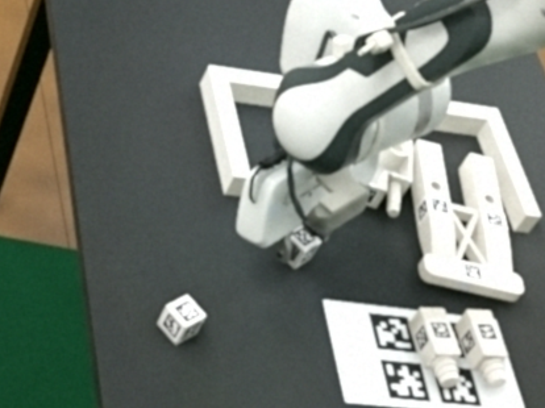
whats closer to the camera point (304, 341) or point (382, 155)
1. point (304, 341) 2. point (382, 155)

1.

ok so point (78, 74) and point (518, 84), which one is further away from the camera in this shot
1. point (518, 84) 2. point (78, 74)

1.

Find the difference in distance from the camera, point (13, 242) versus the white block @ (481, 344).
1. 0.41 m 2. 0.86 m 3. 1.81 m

2.

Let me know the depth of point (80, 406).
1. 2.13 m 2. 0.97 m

1.

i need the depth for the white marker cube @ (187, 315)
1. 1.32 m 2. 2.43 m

1.

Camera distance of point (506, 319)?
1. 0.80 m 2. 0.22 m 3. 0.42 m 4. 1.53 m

4.

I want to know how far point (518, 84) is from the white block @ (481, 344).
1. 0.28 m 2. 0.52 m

2.

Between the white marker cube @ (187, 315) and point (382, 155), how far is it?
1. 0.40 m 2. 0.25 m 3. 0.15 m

1.

